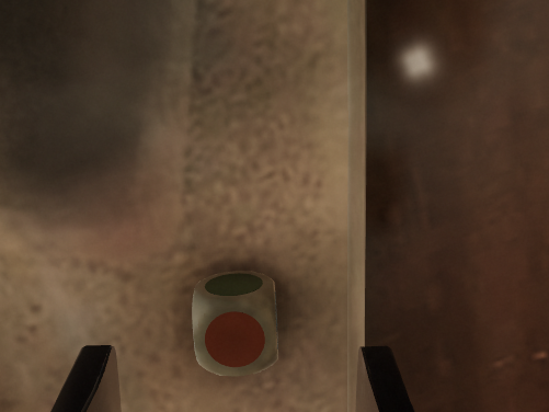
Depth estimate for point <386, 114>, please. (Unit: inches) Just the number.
8.2
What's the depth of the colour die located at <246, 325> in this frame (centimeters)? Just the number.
19.2
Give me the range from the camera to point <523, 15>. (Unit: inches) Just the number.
7.9
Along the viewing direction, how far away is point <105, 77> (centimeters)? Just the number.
19.8
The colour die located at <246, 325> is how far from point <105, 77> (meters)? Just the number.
0.071
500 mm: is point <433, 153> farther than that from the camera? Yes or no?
no
